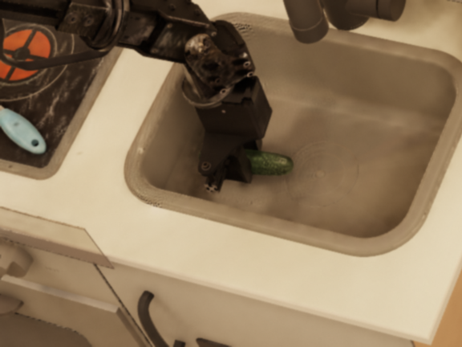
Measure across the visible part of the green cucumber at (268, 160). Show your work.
True size ~ 1.9 cm
Opposite edges: (267, 175), (270, 151)
Size in pixels = sqrt((270 - 267)**2 + (175 - 151)**2) = 24 px
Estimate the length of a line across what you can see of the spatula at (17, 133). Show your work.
True size ~ 1.9 cm
Opposite edges: (12, 140), (28, 121)
Size in pixels = sqrt((28 - 12)**2 + (140 - 121)**2) = 25 px
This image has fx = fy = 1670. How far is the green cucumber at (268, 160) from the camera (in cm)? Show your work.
Distance from the camera = focal length * true size / size in pixels = 1670 * 1.9 / 24 = 132.2 cm
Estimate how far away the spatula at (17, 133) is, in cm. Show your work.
Distance from the camera = focal length * true size / size in pixels = 1670 * 1.9 / 25 = 126.9 cm
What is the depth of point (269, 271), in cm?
118.5
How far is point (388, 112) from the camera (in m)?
1.31
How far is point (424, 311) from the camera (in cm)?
113.7
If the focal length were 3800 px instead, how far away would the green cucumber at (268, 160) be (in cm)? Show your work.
Distance from the camera = focal length * true size / size in pixels = 3800 * 1.9 / 24 = 300.8 cm
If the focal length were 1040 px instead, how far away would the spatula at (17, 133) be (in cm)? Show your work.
Distance from the camera = focal length * true size / size in pixels = 1040 * 1.9 / 25 = 79.0 cm
